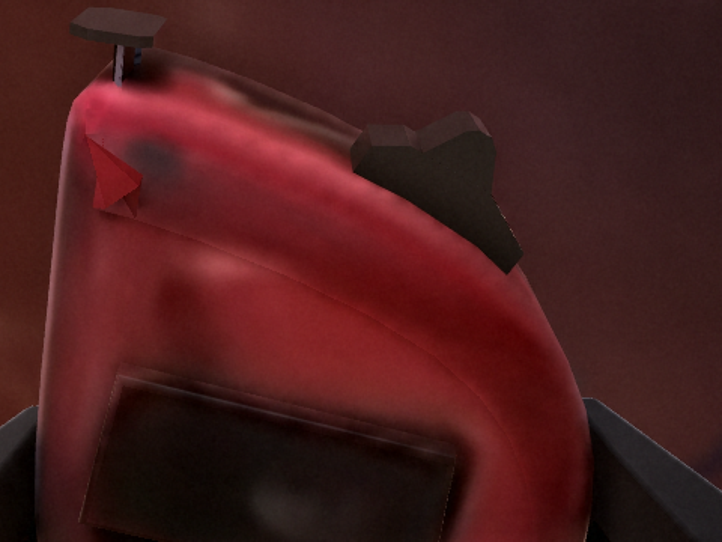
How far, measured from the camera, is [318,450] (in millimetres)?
90

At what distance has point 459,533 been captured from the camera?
98 millimetres

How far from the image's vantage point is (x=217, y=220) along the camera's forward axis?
0.280 ft

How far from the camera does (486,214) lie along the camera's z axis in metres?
0.097

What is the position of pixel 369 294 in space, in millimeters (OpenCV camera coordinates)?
(1, 2, 88)

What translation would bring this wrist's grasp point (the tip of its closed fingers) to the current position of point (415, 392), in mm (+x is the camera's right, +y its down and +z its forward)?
(10, -9, -27)

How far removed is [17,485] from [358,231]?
4.3 centimetres

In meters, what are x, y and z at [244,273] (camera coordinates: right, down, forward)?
(-0.010, 0.000, 0.086)

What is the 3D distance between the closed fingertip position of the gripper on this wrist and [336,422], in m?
0.029

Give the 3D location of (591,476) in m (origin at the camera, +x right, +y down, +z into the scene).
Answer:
(0.024, 0.021, 0.104)

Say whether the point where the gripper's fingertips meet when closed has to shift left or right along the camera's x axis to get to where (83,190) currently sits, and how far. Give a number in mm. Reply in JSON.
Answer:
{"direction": "left", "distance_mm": 18}

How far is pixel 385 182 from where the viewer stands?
9.5 cm

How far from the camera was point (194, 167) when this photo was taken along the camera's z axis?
0.279ft

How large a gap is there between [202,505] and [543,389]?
0.109 feet

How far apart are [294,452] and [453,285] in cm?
2.1

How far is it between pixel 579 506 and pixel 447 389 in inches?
0.80

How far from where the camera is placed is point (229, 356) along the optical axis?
0.089m

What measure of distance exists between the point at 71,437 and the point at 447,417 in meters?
0.035

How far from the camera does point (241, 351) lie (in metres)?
0.089

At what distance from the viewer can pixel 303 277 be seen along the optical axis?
0.285 feet

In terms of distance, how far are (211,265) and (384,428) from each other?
22mm
